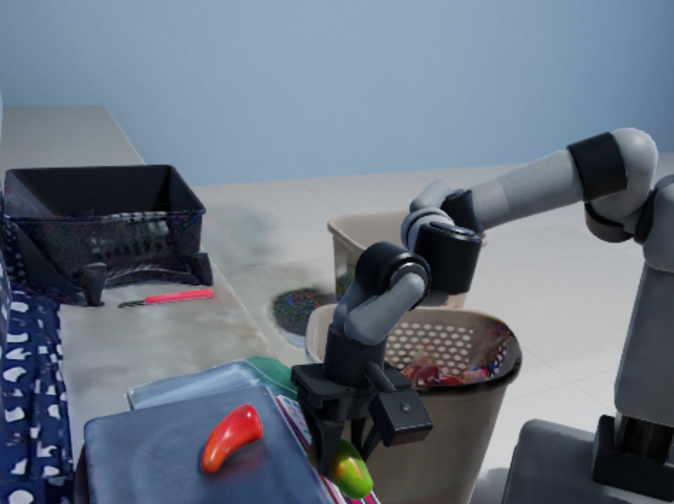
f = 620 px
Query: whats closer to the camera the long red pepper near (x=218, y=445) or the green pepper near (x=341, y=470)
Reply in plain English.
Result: The green pepper sits closer.
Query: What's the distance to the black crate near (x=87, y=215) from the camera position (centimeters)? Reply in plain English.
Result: It's about 157.3 centimeters away.
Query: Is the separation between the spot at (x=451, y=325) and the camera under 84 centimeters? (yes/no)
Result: No
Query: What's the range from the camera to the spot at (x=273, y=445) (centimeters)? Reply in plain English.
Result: Looks like 74.6 centimeters.
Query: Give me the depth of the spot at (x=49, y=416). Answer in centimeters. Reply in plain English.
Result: It's about 95.0 centimeters away.
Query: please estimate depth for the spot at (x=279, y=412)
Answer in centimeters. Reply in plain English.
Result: It's roughly 80.5 centimeters from the lens.
